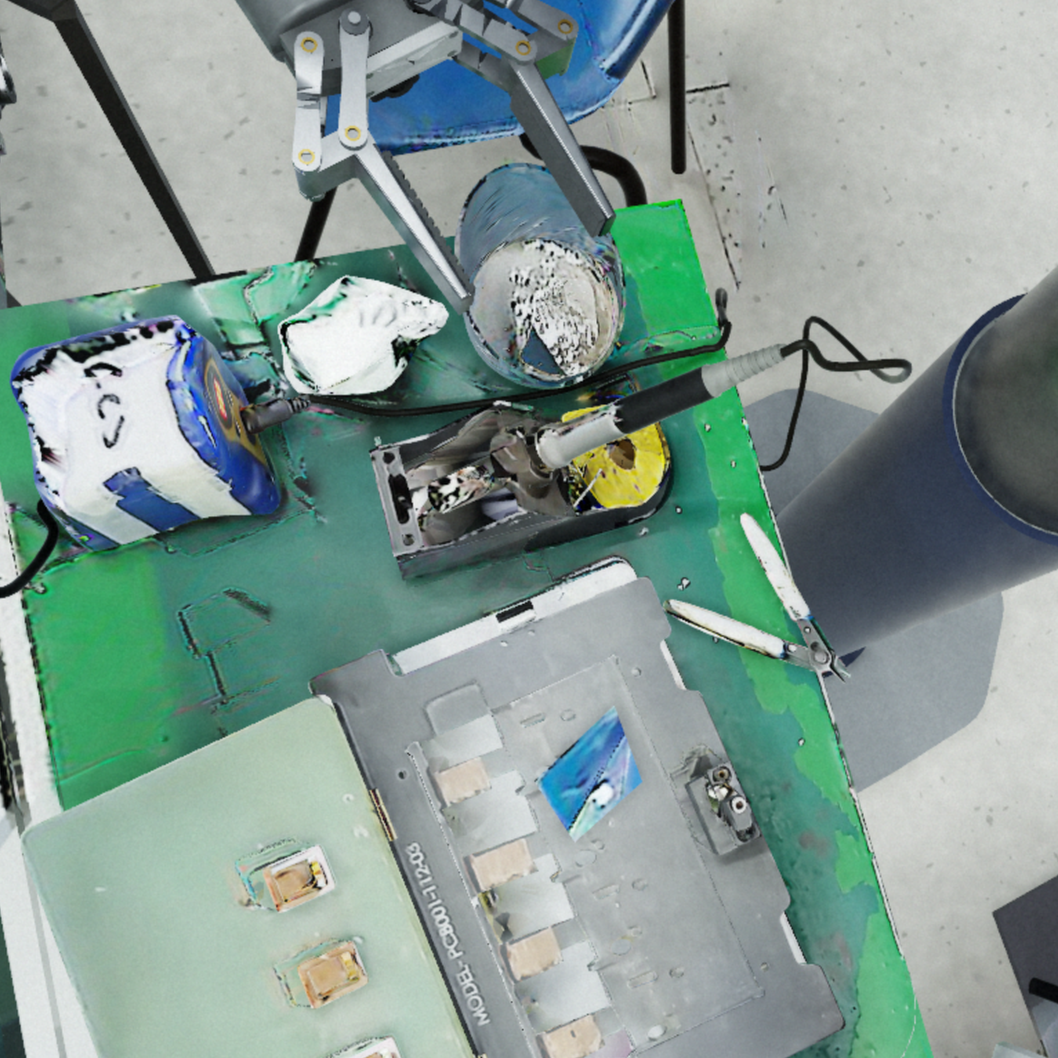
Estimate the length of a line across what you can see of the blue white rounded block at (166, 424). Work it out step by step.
True span: about 15.0 cm
Edge pixels: (31, 454), (307, 394)
Apparent span = sqrt((307 - 31)^2 + (454 - 394)^2) = 282 px
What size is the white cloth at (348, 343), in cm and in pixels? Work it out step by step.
True span: about 9.5 cm
Edge pixels: (292, 386), (415, 294)
Apparent span = sqrt((415 - 292)^2 + (386 - 294)^2) = 154 px
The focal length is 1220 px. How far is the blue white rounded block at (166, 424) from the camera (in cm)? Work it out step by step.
Depth = focal length * true span / apparent span = 1220 * 15.0 / 282 = 64.9 cm
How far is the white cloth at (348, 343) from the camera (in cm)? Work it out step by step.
Depth = focal length * true span / apparent span = 1220 * 9.5 / 154 = 75.3 cm
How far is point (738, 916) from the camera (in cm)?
60.3
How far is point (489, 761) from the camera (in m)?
0.606
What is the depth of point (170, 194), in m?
1.086
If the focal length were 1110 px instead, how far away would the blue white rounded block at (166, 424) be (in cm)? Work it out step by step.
Depth = focal length * true span / apparent span = 1110 * 15.0 / 282 = 59.0 cm
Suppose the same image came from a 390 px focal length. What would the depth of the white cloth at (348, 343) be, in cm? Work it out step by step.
Depth = focal length * true span / apparent span = 390 * 9.5 / 154 = 24.1 cm
